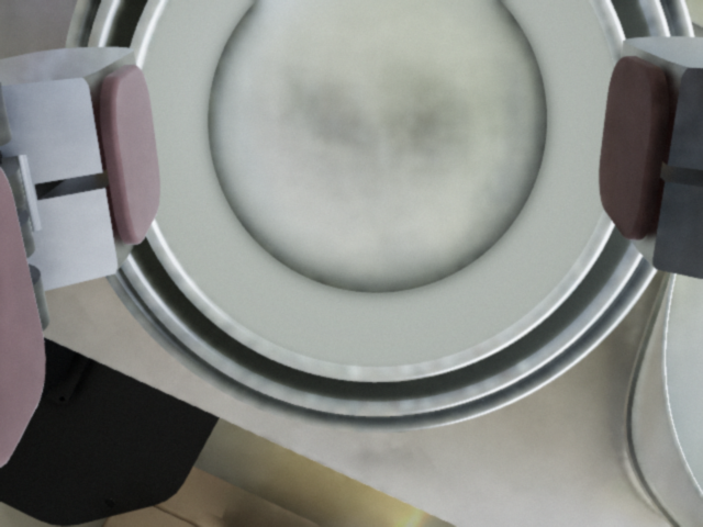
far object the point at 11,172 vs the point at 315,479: point at 315,479
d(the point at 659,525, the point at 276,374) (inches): 12.3
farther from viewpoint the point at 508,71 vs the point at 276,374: point at 508,71
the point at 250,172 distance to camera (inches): 11.4
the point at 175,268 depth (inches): 8.7
